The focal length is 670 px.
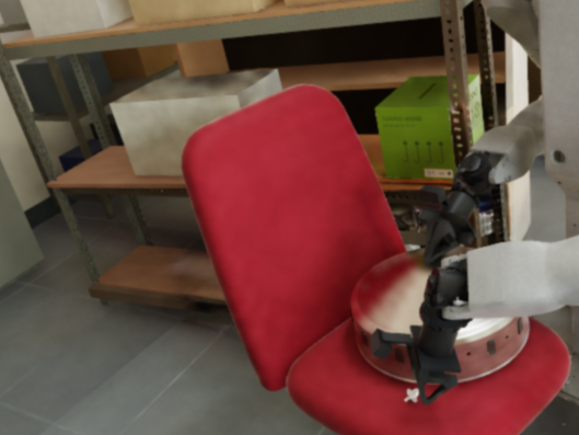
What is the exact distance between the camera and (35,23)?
2.114 meters

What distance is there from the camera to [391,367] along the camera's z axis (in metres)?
1.260

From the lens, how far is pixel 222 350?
2.225m

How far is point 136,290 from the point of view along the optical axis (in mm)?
2503

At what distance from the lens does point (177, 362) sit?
7.283ft

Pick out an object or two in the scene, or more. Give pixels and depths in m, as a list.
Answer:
- green carton (400, 123): 1.634 m
- red swivel chair (282, 208): 1.401 m

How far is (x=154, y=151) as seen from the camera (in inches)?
84.44

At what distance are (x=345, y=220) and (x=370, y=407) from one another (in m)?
0.439

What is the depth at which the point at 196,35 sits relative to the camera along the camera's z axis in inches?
70.50

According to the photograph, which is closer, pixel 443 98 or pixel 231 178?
pixel 231 178

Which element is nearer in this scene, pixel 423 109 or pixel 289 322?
pixel 289 322

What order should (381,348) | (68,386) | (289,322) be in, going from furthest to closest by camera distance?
(68,386) → (289,322) → (381,348)

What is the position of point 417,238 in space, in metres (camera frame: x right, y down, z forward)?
(0.495, 0.080, 2.595)

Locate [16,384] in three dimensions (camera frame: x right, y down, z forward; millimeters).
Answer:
(-930, 568, 2310)

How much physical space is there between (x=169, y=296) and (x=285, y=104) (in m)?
1.198

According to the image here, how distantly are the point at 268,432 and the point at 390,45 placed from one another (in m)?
1.317

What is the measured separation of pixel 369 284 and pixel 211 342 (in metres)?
1.042

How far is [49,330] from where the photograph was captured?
2581 millimetres
